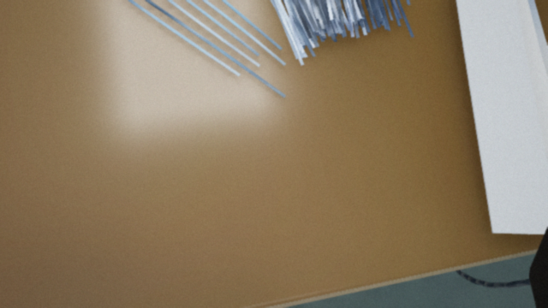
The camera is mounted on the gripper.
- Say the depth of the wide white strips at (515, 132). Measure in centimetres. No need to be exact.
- 26 centimetres.
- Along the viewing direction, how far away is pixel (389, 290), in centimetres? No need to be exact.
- It's about 99 centimetres away.
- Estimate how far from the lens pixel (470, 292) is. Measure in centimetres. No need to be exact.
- Somewhere near 101 centimetres.
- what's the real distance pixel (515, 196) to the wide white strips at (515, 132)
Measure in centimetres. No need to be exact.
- I get 3 centimetres.
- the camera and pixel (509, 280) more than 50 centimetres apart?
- yes
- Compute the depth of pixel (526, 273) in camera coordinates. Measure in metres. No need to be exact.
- 1.03 metres or so.
